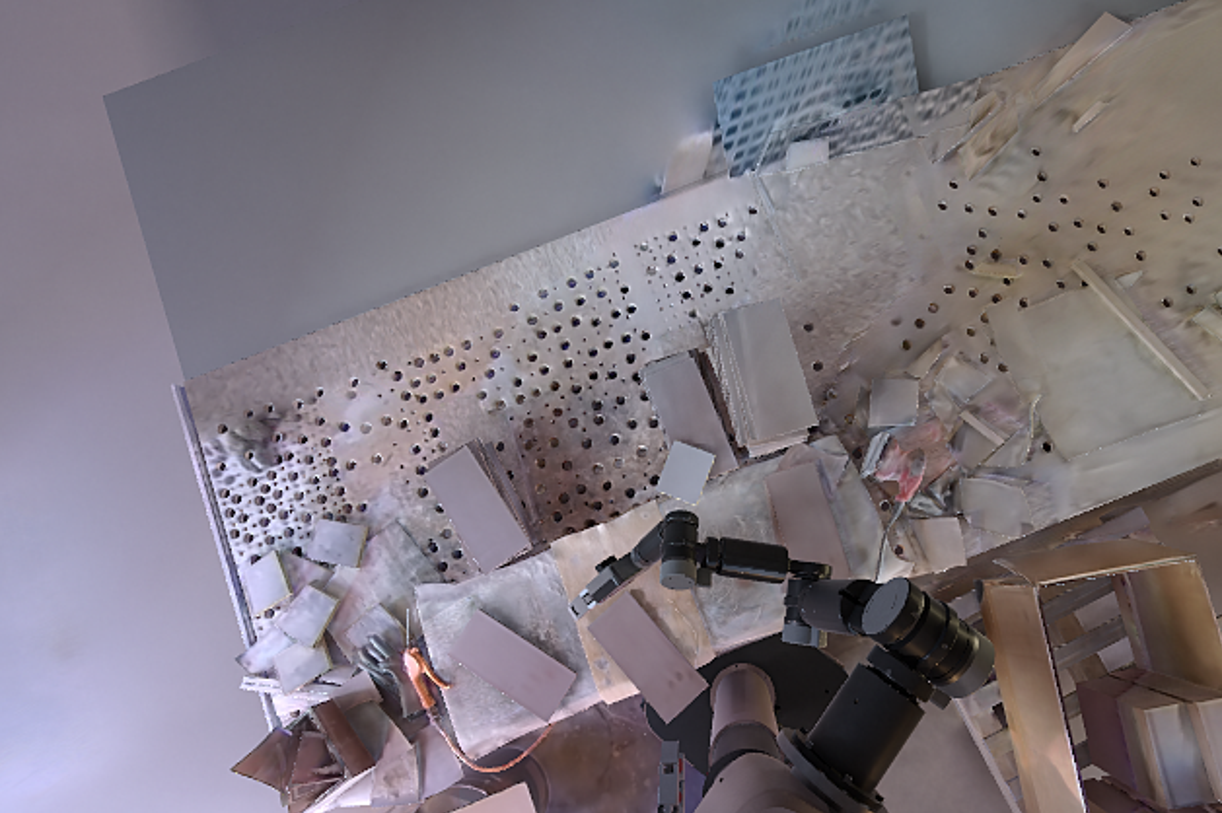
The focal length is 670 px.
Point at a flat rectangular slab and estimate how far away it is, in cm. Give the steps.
Pixel: (471, 487)
Edge pixels: (444, 461), (507, 558)
Apparent size = sqrt((507 - 444)**2 + (558 - 461)**2) = 116 px
True size ~ 26.9 cm
Depth = focal length * true size / apparent size = 670 * 26.9 / 116 = 155.4 cm
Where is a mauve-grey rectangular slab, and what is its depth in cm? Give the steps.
Pixel: (489, 656)
Edge pixels: (462, 632), (562, 698)
Apparent size = sqrt((562 - 462)**2 + (698 - 632)**2) = 120 px
True size ~ 27.0 cm
Depth = focal length * true size / apparent size = 670 * 27.0 / 120 = 150.8 cm
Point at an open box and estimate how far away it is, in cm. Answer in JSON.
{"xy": [1170, 600], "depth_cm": 183.2}
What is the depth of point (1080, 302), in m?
1.624
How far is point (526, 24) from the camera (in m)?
1.824
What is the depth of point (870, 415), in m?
1.584
